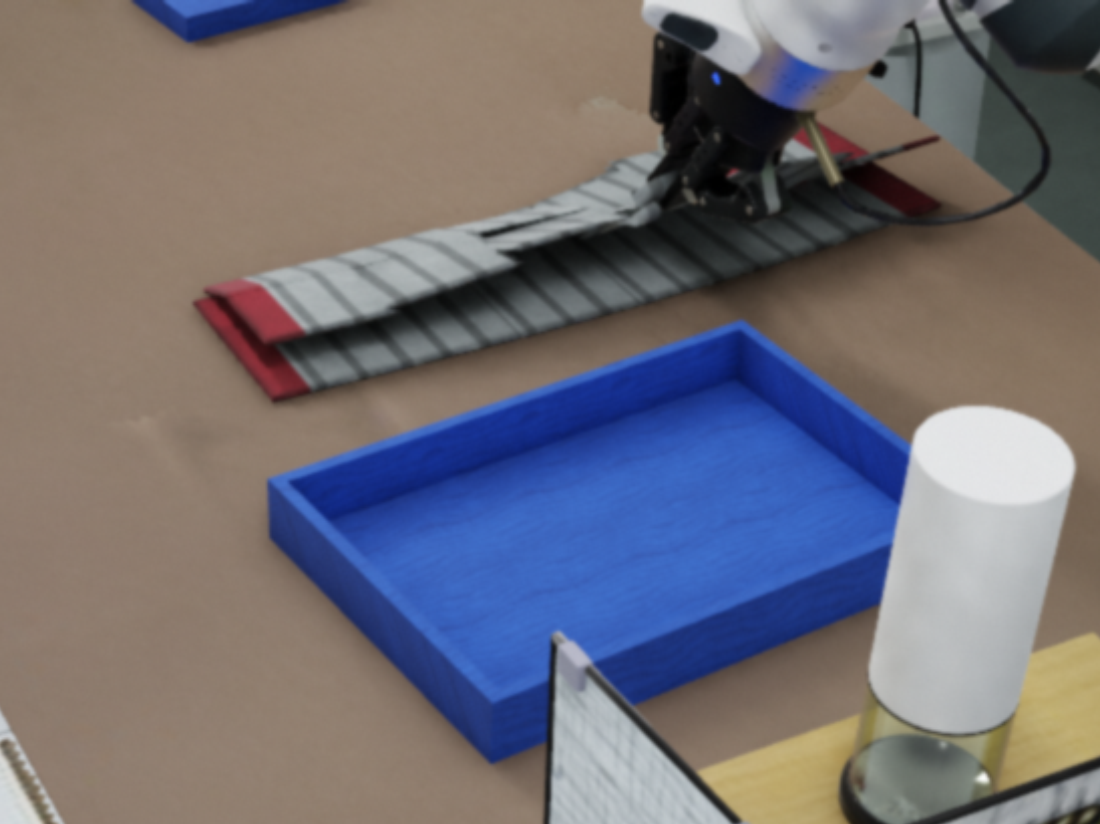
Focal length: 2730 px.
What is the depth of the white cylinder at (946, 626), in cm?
103.3
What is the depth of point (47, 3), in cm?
200.8
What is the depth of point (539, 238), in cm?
163.4
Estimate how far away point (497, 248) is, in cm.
164.7
